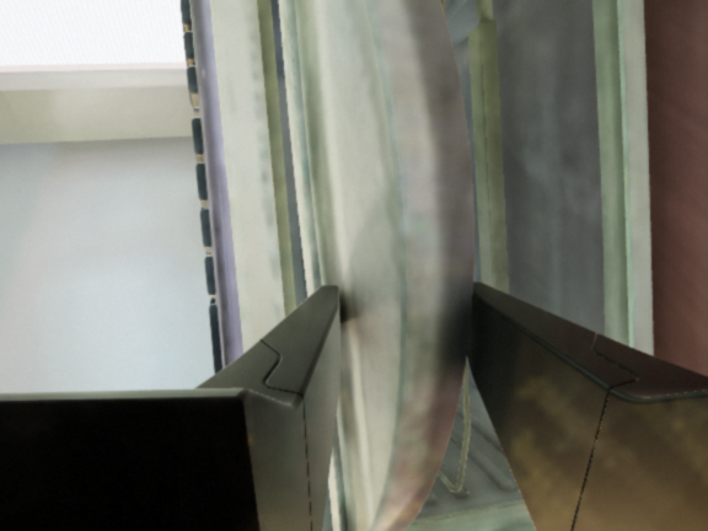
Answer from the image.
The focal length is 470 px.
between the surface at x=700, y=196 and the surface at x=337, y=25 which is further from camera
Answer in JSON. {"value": "surface at x=700, y=196"}
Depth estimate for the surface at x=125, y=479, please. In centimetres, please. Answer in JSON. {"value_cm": 3.7}
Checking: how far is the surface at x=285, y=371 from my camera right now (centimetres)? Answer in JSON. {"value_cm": 6.3}
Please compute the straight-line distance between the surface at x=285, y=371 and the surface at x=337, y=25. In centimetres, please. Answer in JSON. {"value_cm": 7.2}
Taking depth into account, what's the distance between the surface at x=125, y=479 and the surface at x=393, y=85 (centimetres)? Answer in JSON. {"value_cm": 7.5}
